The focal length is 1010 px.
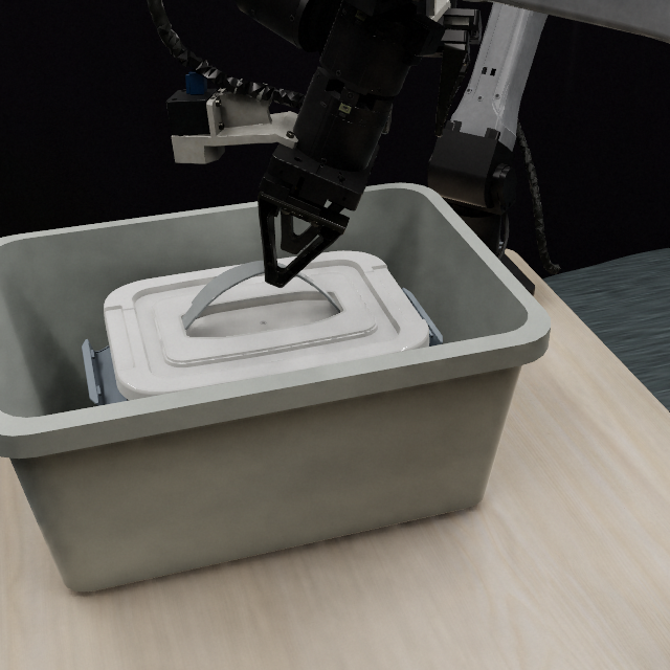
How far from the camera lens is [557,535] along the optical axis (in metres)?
0.789

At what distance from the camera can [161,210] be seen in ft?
6.483

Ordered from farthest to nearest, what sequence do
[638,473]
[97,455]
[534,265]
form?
[534,265] > [638,473] > [97,455]

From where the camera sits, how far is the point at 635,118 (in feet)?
7.258

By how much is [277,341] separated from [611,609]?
313 mm

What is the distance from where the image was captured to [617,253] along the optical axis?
2394mm

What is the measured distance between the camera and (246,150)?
1.916 meters

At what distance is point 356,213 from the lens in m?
0.908

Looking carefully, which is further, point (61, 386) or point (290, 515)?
point (61, 386)

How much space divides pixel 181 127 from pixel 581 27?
1542 mm

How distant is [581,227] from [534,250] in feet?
0.436

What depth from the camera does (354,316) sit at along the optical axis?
796mm

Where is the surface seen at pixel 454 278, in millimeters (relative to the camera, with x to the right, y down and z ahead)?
(101, -47, 846)

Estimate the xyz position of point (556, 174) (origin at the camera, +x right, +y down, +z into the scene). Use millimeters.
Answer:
(479, -348, 2179)

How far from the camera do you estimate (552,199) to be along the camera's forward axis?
7.251 ft

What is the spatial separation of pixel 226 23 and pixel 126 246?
1.032 m

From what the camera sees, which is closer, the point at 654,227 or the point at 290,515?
the point at 290,515

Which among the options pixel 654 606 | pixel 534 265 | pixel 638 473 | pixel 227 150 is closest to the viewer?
pixel 654 606

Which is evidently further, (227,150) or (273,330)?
(227,150)

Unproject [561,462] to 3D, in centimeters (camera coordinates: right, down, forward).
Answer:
(19.4, 10.9, 86.3)

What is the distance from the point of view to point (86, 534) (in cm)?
69.9

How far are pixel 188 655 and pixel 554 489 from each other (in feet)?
1.077

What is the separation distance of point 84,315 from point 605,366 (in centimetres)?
49.6
